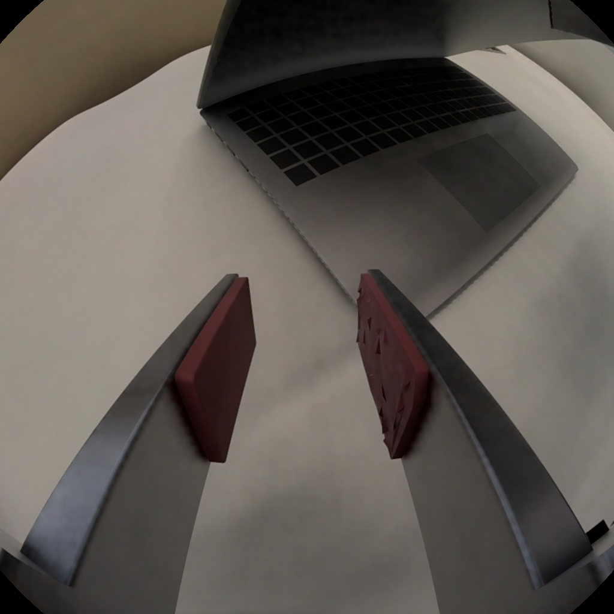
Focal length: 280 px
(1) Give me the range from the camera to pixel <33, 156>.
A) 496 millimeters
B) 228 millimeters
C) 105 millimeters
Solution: B
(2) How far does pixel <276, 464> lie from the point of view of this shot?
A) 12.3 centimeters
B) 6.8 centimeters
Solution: A
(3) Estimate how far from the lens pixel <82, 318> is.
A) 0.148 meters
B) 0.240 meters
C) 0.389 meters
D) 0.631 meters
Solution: A
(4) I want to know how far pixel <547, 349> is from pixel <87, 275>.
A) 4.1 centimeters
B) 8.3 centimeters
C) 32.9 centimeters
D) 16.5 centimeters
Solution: C
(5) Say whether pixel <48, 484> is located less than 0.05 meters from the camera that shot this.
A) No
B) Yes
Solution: A
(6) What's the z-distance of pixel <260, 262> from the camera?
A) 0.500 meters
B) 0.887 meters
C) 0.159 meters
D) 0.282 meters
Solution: C
